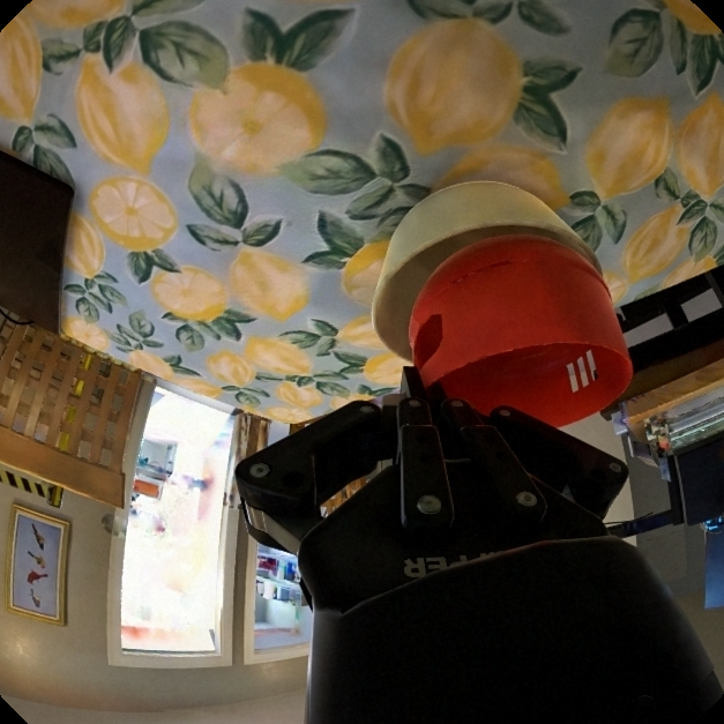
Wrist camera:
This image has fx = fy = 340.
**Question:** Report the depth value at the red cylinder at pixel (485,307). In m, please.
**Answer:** 0.129 meters

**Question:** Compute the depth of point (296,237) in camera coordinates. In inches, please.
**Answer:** 8.8 inches

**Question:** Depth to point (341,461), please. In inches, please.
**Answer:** 4.9 inches

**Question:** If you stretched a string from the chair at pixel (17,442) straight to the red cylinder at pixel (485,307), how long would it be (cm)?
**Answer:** 89.7 centimeters

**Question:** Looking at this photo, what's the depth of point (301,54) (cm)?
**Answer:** 11.4 centimeters

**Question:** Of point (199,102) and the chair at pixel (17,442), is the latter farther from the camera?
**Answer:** yes

